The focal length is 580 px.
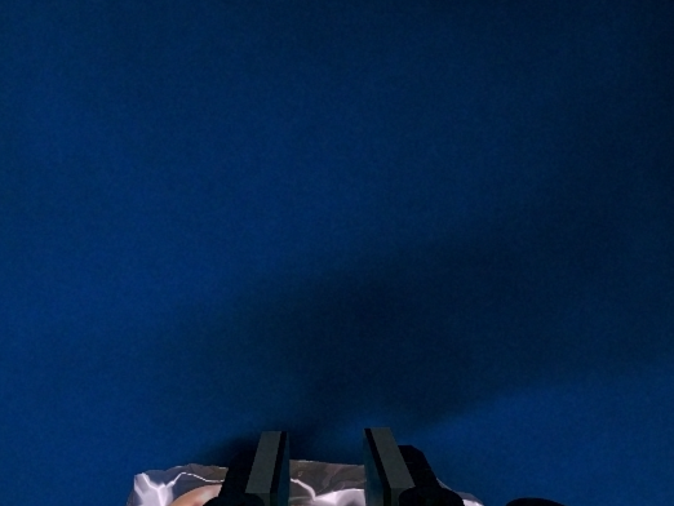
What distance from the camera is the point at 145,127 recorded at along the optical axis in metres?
0.13

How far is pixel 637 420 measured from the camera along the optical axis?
0.18 meters

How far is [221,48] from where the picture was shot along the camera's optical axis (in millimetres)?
127

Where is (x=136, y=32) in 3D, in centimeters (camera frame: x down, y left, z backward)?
(-4.7, 4.3, -12.4)

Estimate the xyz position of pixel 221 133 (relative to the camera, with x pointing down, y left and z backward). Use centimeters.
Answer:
(-2.8, 2.7, -13.5)

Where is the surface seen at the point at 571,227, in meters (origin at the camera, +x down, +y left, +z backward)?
(-0.006, -0.060, -0.152)

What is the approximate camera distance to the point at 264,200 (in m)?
0.14

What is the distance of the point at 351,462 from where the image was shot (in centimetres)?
18.0

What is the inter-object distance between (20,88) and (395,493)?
0.12m

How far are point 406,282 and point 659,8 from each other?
0.08m

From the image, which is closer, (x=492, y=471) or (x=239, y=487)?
(x=239, y=487)

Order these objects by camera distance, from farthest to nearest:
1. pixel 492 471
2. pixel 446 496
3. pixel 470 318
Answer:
pixel 492 471 → pixel 470 318 → pixel 446 496

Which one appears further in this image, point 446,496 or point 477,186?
point 477,186

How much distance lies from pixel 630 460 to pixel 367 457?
0.10 m

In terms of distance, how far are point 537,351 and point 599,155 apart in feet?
0.19

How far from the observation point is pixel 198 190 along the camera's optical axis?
140 mm

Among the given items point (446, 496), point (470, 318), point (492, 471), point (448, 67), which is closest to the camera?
point (446, 496)

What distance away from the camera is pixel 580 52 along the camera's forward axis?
0.437ft

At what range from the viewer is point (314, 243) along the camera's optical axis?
148 millimetres

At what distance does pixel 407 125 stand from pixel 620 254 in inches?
2.67

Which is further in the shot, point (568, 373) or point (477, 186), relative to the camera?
point (568, 373)

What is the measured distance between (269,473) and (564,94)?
108 millimetres

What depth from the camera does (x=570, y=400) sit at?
17.6 cm
